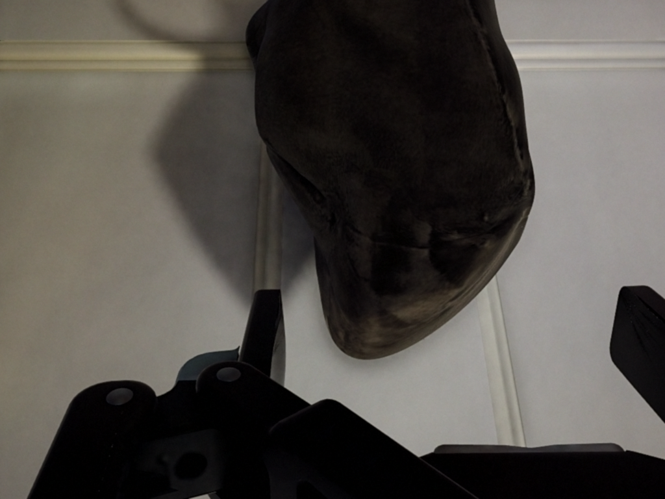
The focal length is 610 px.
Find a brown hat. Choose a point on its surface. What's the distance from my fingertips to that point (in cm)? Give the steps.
Where the fingertips would meet: pixel (439, 299), depth ≈ 16.9 cm
Brown hat: pixel (346, 115), depth ≈ 20.9 cm
Ahead = object depth - fingertip depth = 20.9 - 16.9 = 4.0 cm
Right of the fingertips ≈ -2.5 cm
Down from the fingertips ≈ -6.0 cm
Distance = √(ahead² + right² + down²) = √(4.0² + (-2.5)² + (-6.0)²) = 7.6 cm
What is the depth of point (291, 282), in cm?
29.4
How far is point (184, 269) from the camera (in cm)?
31.0
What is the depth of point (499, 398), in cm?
26.9
